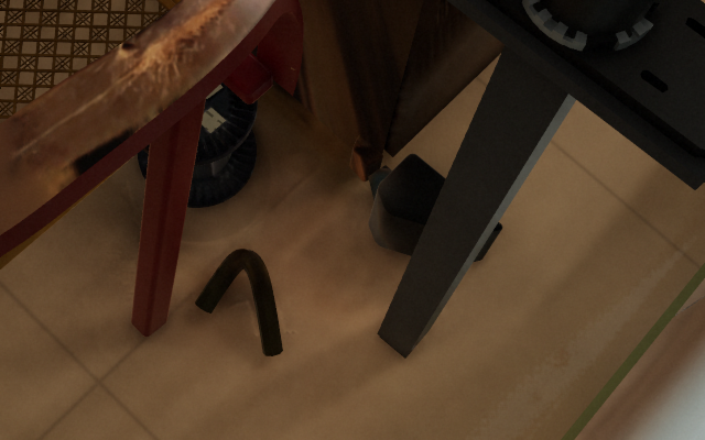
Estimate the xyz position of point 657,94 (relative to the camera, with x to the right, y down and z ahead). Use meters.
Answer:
(0.150, -0.062, 0.524)

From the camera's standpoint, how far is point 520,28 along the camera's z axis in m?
0.542

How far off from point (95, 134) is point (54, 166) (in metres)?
0.029

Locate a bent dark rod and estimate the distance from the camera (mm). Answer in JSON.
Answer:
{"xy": [259, 287], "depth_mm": 1207}

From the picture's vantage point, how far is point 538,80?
59.5cm

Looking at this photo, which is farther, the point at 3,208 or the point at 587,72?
the point at 3,208

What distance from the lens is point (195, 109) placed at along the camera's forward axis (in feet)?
2.840

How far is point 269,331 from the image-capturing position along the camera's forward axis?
1217mm

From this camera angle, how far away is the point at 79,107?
616mm

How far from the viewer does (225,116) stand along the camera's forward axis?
3.879 ft

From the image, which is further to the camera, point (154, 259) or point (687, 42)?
point (154, 259)

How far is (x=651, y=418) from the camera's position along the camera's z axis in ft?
2.625

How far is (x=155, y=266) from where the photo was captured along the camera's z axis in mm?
1080

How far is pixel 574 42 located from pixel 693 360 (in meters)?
0.400

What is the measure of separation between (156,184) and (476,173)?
33.7 cm

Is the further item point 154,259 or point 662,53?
point 154,259

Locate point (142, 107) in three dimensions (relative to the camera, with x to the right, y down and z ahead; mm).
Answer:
(-122, -66, 620)

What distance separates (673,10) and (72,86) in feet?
1.108
